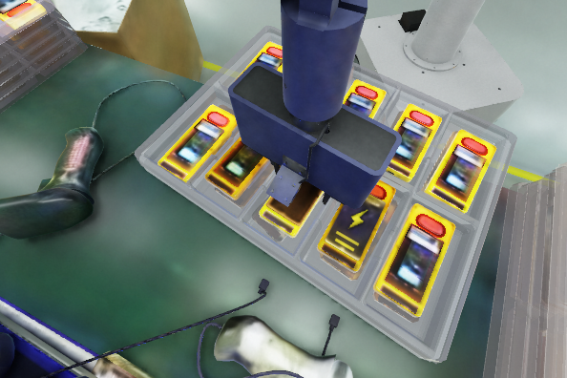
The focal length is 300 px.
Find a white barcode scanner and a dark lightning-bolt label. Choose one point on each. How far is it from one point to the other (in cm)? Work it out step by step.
White barcode scanner: at (255, 353), depth ~ 31.5 cm
Dark lightning-bolt label: at (354, 231), depth ~ 38.2 cm
Gap across the image ~ 16.4 cm
Depth gap = 38.2 - 31.5 = 6.7 cm
Straight-line distance = sqrt(gap across the image**2 + depth gap**2) = sqrt(16.4**2 + 6.7**2) = 17.7 cm
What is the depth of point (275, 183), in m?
0.300
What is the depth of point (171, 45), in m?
1.298
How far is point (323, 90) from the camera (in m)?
0.187
